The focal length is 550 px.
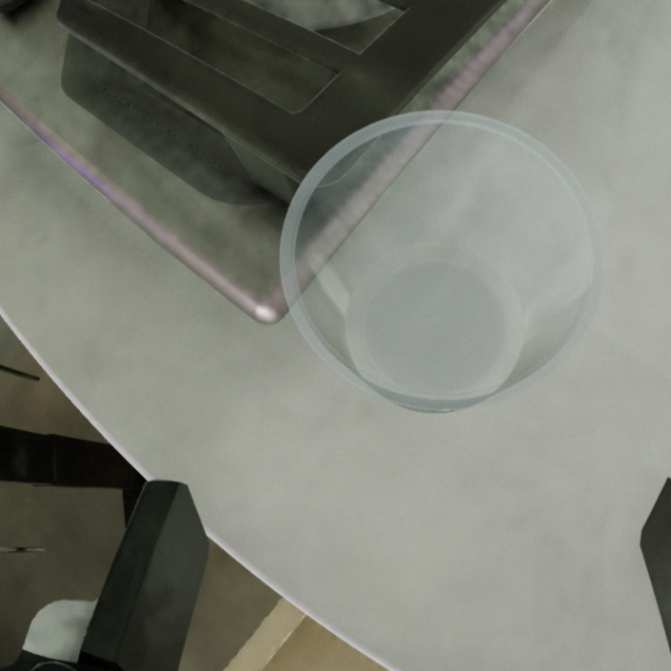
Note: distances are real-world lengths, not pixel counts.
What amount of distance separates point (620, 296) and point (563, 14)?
0.14m

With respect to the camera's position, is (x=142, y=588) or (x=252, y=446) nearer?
(x=142, y=588)

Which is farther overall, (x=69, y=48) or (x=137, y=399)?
(x=69, y=48)

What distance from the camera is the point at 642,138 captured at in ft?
0.58

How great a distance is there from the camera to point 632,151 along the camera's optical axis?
6.97 inches

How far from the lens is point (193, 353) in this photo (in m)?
0.18

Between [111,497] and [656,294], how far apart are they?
1.22 meters

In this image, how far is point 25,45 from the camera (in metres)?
0.23

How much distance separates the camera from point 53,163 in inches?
8.42

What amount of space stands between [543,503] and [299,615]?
16.2 cm

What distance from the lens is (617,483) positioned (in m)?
0.15

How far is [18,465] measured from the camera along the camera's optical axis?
67.2cm

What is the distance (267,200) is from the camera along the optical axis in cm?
18.3

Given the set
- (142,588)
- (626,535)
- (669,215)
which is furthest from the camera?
(669,215)

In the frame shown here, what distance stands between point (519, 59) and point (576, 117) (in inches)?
1.42

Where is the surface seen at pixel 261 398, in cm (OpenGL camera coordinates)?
(-2.4, -2.0, -17.4)

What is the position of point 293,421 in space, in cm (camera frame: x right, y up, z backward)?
(-1.3, -2.7, -17.1)
